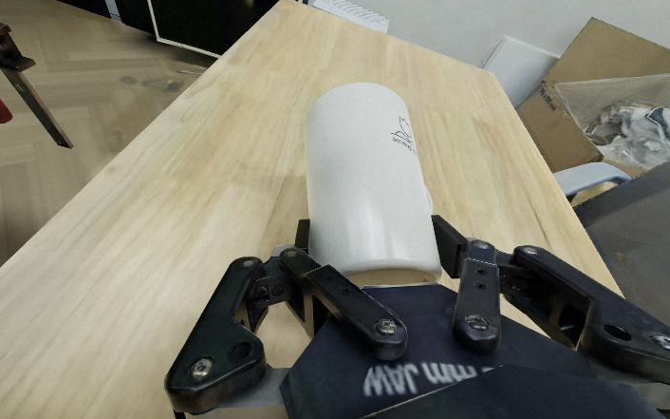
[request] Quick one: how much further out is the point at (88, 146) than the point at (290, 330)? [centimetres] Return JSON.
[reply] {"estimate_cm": 78.5}
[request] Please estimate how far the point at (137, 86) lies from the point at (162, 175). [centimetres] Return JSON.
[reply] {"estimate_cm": 141.4}
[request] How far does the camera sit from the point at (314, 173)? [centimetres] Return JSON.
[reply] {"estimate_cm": 15.9}
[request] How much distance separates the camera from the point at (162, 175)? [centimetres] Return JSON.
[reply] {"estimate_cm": 21.3}
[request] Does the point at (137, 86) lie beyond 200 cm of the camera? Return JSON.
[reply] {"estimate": false}
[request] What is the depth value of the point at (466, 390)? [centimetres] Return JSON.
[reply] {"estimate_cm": 4.0}
